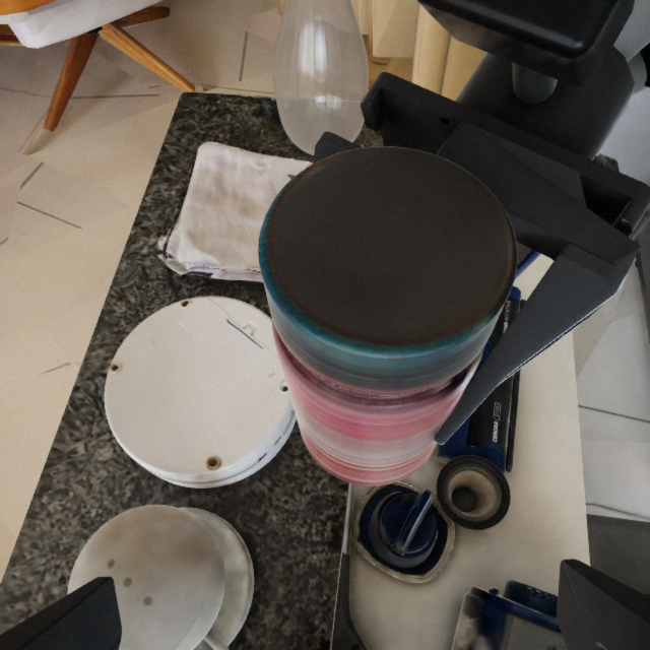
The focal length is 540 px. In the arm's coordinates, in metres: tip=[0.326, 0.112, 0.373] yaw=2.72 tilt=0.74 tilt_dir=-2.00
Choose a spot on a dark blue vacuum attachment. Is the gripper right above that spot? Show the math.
Dark blue vacuum attachment: pixel (390, 522)
Where the gripper would land: (344, 603)
Error right in the picture ~ 0.046 m
Error up in the picture ~ 0.064 m
Picture right, in the arm's axes = (cos(yaw), sin(yaw)) = (cos(2.72), sin(2.72)) = (-0.912, 0.409)
Picture up, in the arm's axes = (-sin(yaw), cos(yaw)) = (-0.409, -0.912)
Move = error right * picture right + error up * picture up = 0.046 * (-0.912, 0.409) + 0.064 * (-0.409, -0.912) = (-0.068, -0.040) m
Goal = tip + move = (0.326, 0.112) + (-0.068, -0.040) = (0.258, 0.072) m
Length of the move = sqrt((-0.068)**2 + (-0.040)**2) = 0.079 m
Lined up (within 0.02 m)? 0.079 >= 0.02, so no
